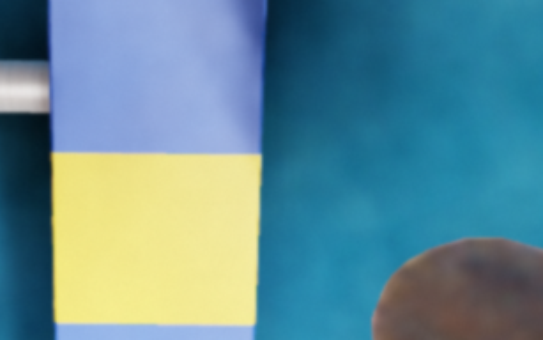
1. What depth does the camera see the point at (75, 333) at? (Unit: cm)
11.8
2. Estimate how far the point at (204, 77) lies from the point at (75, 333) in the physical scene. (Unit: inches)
1.2
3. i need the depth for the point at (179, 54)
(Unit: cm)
10.9
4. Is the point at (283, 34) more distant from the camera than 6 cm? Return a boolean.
True
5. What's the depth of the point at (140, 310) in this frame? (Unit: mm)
118
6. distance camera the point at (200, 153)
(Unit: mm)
112
